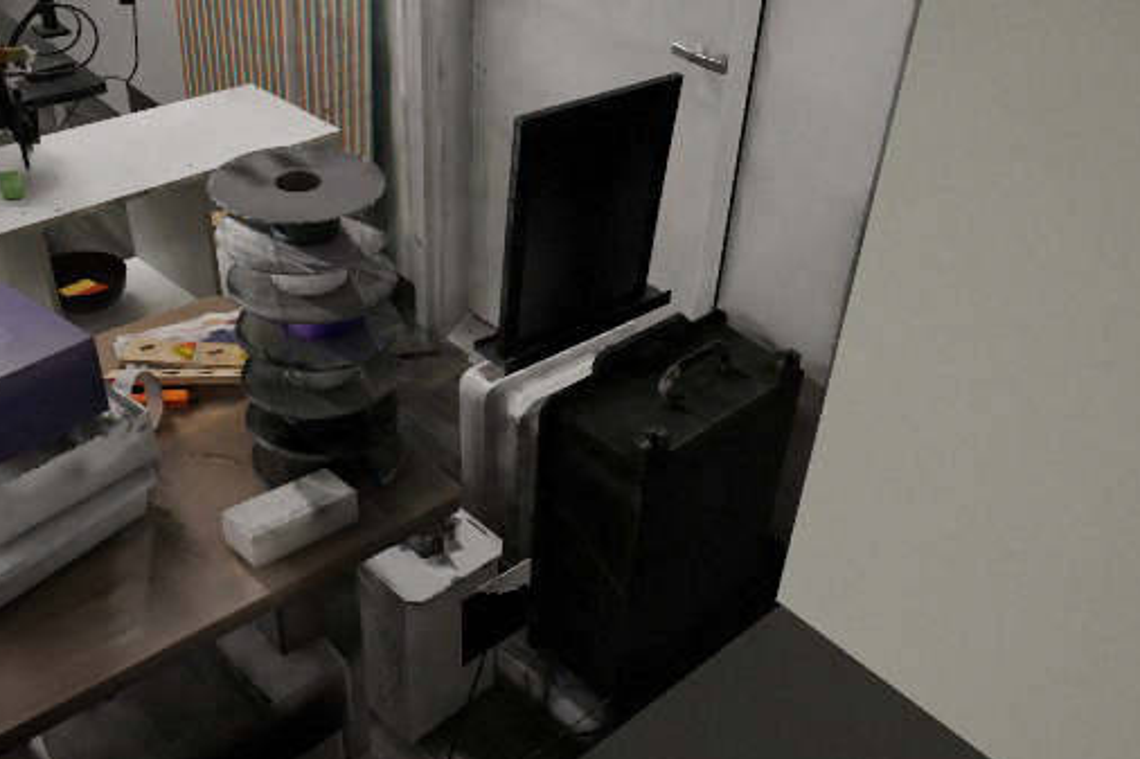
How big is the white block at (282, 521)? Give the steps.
Actual size ≈ 16.3 cm
Opposite edges: (227, 545), (353, 491)
Size in the image = √((353 − 227)² + (545 − 491)²) = 137 px
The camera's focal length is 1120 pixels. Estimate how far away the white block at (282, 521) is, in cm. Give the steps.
Depth = focal length × actual size ÷ size in the image = 1120 × 16.3 ÷ 137 = 133.3 cm
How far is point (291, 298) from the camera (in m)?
1.358
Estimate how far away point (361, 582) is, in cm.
192.8
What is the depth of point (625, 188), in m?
1.451
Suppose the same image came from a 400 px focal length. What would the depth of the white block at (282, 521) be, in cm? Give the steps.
Depth = focal length × actual size ÷ size in the image = 400 × 16.3 ÷ 137 = 47.6 cm
